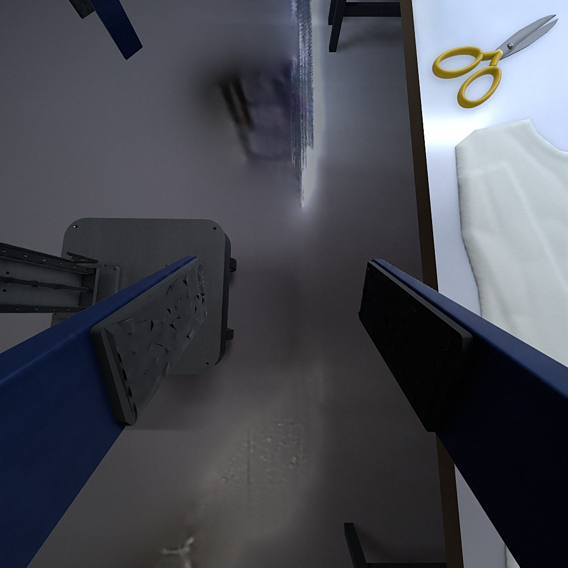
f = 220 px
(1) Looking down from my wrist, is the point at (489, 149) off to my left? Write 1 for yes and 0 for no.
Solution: 0
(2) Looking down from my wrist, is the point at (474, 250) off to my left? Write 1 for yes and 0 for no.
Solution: 0
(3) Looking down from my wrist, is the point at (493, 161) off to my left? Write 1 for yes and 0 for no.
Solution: 0
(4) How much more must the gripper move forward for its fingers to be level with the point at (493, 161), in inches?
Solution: 11.4 in
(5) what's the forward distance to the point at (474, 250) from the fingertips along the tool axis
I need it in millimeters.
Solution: 223 mm
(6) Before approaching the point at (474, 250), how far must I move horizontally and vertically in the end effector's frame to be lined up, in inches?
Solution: right: 10.3 in, down: 1.3 in
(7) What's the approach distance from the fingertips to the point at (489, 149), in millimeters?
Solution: 299 mm
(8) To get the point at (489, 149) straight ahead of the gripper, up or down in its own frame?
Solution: up
